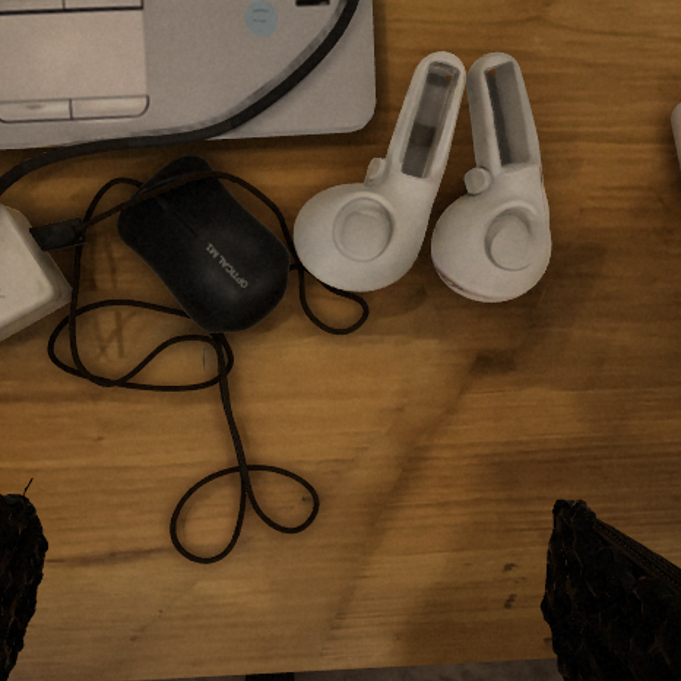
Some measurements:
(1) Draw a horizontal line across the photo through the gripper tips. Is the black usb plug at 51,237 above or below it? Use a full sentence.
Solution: The black usb plug at 51,237 appears above the gripper tips in the photo.
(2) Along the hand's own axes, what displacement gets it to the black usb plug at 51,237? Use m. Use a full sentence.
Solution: The gripper should go 0.135 m to the left, 0.035 m down and 0.254 m forward.
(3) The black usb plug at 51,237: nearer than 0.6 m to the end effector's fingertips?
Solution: yep
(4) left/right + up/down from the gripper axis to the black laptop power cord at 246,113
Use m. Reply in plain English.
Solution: 0.029 m to the left and 0.025 m up, then it's aligned.
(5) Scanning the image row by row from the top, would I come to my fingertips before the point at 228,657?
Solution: Yep.
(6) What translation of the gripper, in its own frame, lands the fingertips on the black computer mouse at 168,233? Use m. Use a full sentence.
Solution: It's 0.070 m to the left, 0.031 m down and 0.248 m forward in the gripper's frame.
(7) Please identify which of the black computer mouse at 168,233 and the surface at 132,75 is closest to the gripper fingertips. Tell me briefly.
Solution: The black computer mouse at 168,233 is the closer one.
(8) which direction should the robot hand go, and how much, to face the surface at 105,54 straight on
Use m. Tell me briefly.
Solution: About 0.106 m to the left and 0.052 m up.
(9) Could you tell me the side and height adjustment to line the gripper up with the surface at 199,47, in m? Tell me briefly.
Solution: Approximately 0.055 m to the left and 0.056 m up.
